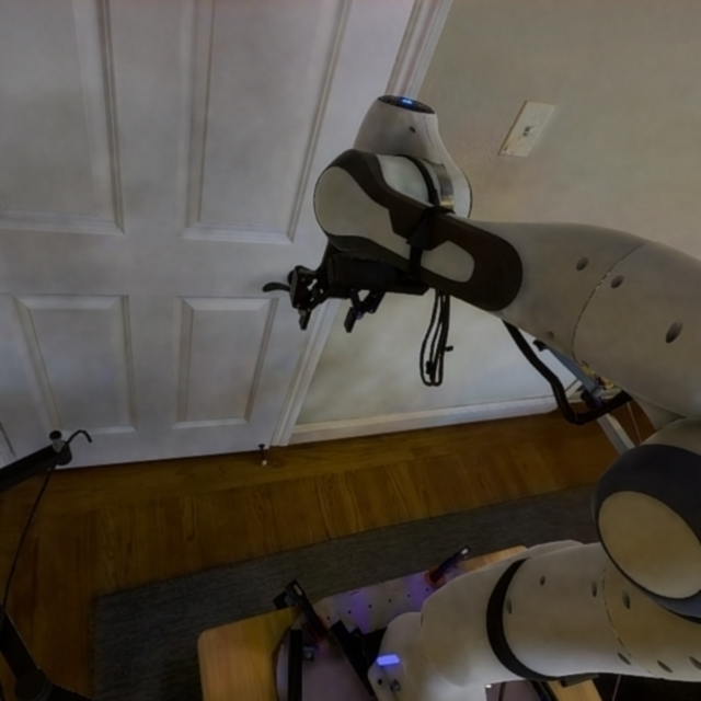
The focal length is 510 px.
Give me the range from the camera to the spot at <508, 41>. Measure in inches. Roughly is fine.
=> Close to 38 inches.
the depth at the spot at <269, 305>? Measure in inches. Roughly is fine.
=> About 52 inches.
From where this photo was taken, how far away is the spot at <392, 199>? Measure in inches. Roughly is fine.
=> Roughly 18 inches.
How far are the spot at <572, 165> and the spot at <269, 305> from each other? Measure in inches. Roughly is fine.
=> About 32 inches apart.
